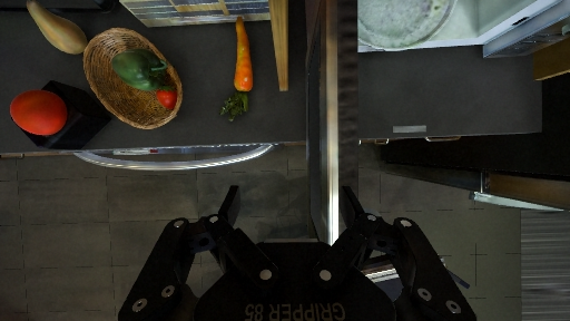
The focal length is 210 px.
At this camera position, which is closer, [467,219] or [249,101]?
[249,101]

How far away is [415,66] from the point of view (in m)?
0.476

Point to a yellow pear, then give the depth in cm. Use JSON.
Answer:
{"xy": [65, 33], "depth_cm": 42.4}

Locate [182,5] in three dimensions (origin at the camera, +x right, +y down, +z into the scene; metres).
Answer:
(-0.207, -0.313, 0.414)

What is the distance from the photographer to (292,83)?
0.480m

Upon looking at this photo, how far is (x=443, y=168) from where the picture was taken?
0.799 metres

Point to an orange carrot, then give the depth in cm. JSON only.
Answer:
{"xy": [244, 75], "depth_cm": 44.0}

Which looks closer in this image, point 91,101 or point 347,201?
point 347,201

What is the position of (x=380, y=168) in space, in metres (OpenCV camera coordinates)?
(0.620, 0.054, 1.337)

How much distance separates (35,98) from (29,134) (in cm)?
8.7

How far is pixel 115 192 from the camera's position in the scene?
4.459 feet

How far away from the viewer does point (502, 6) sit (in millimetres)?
370

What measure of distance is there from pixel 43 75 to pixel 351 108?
711 millimetres

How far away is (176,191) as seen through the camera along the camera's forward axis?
4.444 ft

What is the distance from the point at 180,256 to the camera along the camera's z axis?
113 mm

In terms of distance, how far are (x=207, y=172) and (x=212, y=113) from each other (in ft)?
3.107

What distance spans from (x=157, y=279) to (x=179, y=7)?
516 mm

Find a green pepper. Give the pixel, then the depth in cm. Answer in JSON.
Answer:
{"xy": [137, 68], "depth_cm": 39.6}

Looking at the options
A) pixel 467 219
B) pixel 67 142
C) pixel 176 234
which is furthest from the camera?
pixel 467 219

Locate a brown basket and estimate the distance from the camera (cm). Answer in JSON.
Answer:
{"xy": [126, 90], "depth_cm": 47.6}

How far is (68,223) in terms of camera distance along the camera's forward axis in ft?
4.488
